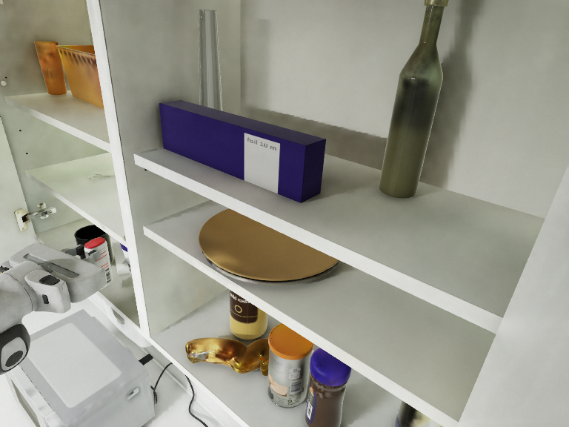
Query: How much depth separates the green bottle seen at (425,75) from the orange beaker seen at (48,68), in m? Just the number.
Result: 0.516
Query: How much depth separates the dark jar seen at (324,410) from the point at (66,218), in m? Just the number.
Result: 0.579
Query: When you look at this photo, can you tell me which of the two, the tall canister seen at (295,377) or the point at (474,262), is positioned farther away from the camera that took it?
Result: tall canister seen at (295,377)
